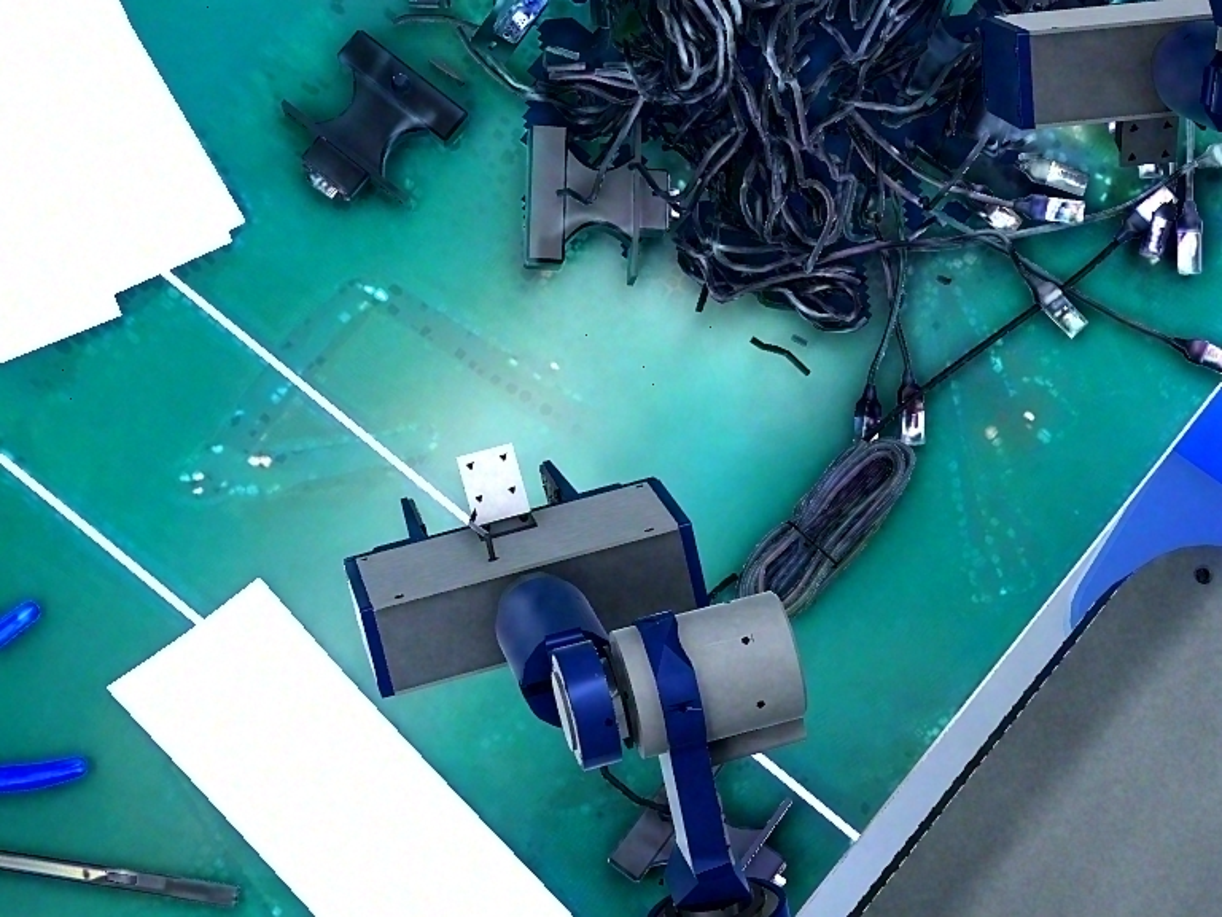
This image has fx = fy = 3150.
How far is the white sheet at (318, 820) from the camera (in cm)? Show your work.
Actual size ≈ 9.3 cm
Edges: (270, 865), (405, 740)
Apparent size = √((405 − 270)² + (865 − 740)²) = 184 px
Distance from the camera = focal length × actual size / apparent size = 3150 × 9.3 / 184 = 159.2 cm
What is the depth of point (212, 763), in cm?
160.2
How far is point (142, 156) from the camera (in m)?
1.65
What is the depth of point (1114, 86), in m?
1.40
